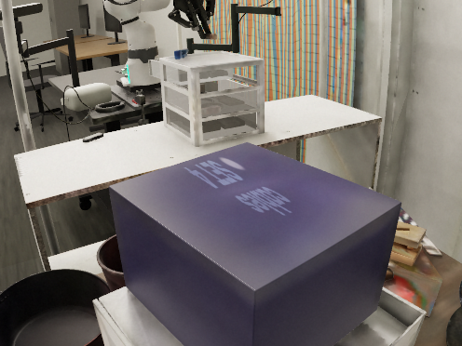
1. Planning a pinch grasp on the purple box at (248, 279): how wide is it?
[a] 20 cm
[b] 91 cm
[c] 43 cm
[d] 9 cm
a
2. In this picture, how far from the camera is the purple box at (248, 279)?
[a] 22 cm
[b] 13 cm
a
